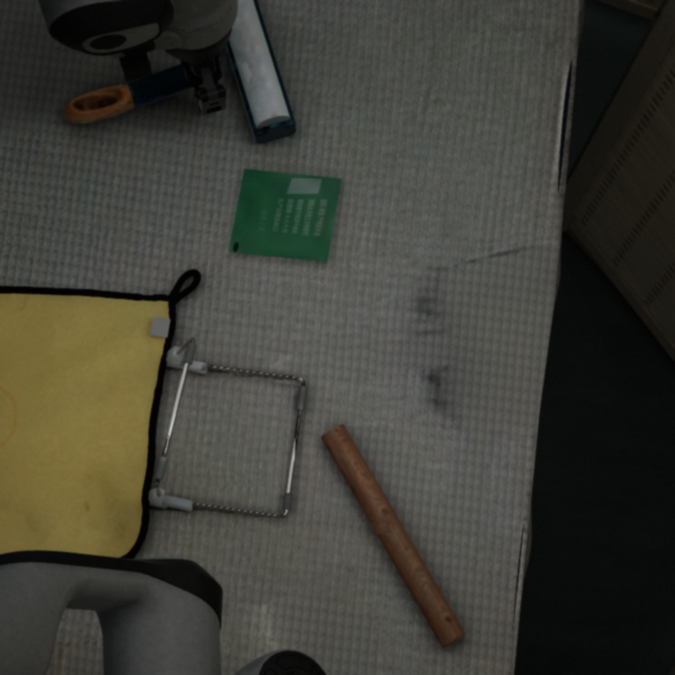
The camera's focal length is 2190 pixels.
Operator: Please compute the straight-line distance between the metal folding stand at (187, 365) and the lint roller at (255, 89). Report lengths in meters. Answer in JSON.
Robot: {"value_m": 0.32}
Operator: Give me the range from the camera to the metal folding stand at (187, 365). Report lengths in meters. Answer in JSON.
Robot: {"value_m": 2.02}
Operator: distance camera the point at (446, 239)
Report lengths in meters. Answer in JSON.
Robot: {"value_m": 2.20}
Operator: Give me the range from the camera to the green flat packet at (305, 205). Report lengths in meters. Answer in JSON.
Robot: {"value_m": 2.20}
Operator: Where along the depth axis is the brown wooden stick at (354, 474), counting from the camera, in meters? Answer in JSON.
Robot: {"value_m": 2.11}
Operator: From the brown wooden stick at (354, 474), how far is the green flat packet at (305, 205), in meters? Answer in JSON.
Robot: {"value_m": 0.28}
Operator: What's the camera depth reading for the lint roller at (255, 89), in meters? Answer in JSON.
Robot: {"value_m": 2.18}
